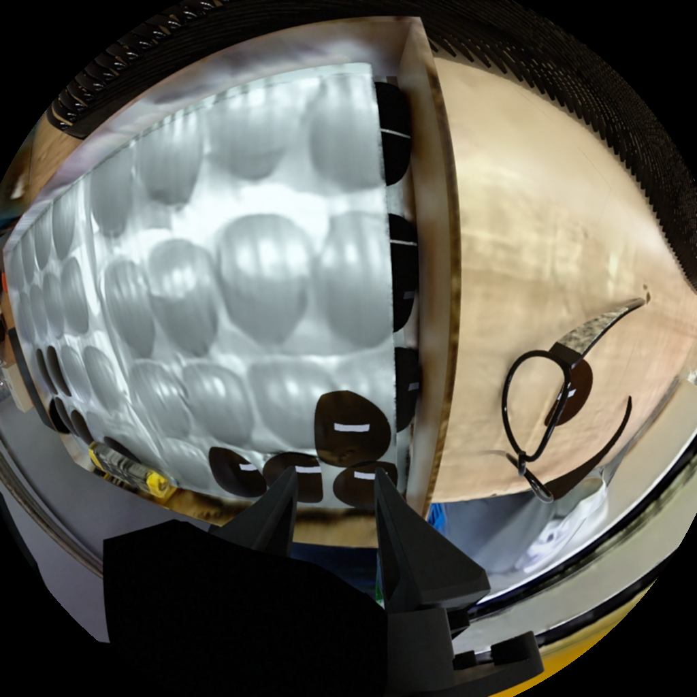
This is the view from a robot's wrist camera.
Q: I want to know how far the brown lens near <361, 423> is from the point at <400, 101>. Give it in inches.
A: 6.6 inches
Q: What's the distance to the brown lens near <361, 423> from the camera position, in inches?
A: 5.5 inches
Q: distance the point at <386, 262> and the brown cardboard tray box near <439, 361>
Give it in inches.
A: 1.9 inches
Q: i need the depth for the point at <386, 262>
Give it in inches.
A: 4.4 inches
Q: Quick one: depth of the brown cardboard tray box near <439, 361>, in inches?
A: 4.1 inches
Q: From the camera, how far is the point at <307, 393>, in inches?
A: 5.5 inches
Q: Depth-wise, the point at <400, 101> or the point at <52, 320>: which comes first?
A: the point at <400, 101>
